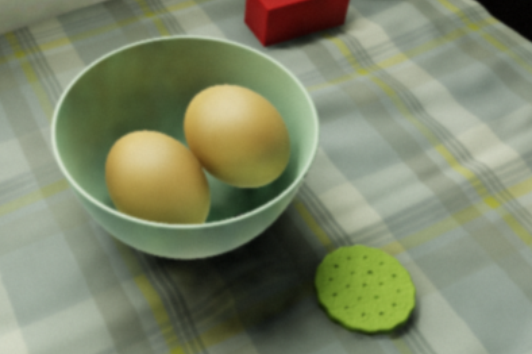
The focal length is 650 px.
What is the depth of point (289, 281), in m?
0.29
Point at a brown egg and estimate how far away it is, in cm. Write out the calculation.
Position in the image: (257, 146)
Edges: (196, 96), (277, 176)
Span in pixels = sqrt((277 - 196)^2 + (176 - 96)^2) = 114 px
Real span: about 5.4 cm
Distance from the camera = focal length * real span / span in pixels = 650 * 5.4 / 114 = 30.8 cm
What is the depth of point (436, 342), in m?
0.28
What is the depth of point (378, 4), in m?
0.44
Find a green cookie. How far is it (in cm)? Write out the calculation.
Position in the image: (350, 277)
Edges: (318, 265), (410, 316)
Span in pixels = sqrt((410 - 318)^2 + (316 - 265)^2) = 105 px
Real span: about 4.4 cm
Distance from the camera = focal length * real span / span in pixels = 650 * 4.4 / 105 = 27.2 cm
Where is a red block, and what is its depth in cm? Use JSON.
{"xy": [307, 14], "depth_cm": 40.3}
